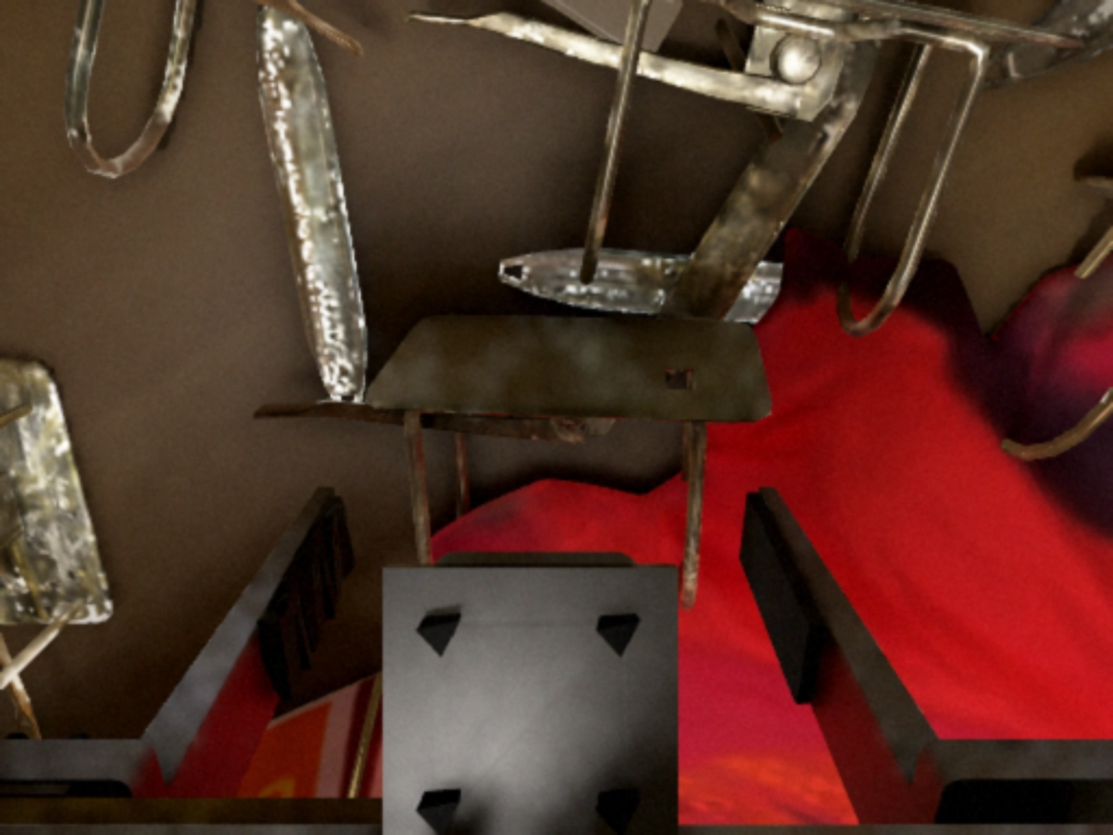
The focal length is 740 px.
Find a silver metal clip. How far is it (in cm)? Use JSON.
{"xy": [805, 81], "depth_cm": 17.0}
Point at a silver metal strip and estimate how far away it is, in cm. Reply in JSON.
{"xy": [292, 114], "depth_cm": 20.0}
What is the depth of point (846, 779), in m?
0.121
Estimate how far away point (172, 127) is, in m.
0.205
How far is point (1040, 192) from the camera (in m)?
0.211
